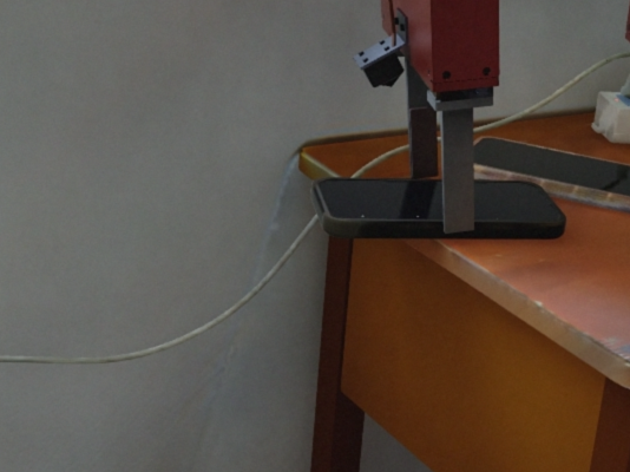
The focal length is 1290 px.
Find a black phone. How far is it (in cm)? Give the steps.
Pixel: (500, 201)
Edges: (313, 207), (561, 210)
Apparent span = sqrt((561 - 313)**2 + (210 - 207)**2) = 248 px
Real span ~ 17.7 cm
Distance from the camera = focal length * real span / apparent span = 1290 * 17.7 / 248 = 92.1 cm
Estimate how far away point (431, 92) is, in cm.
81.5
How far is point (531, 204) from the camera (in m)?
0.922
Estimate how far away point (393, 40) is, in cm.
85.0
